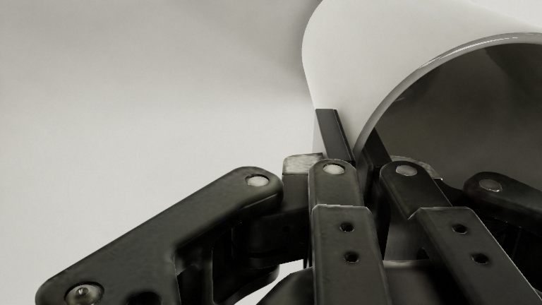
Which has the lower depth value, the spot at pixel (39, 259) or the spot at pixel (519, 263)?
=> the spot at pixel (519, 263)
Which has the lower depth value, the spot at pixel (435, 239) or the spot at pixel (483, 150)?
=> the spot at pixel (435, 239)
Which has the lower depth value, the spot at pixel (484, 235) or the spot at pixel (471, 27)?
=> the spot at pixel (484, 235)
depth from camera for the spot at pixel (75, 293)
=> approximately 8.8 centimeters
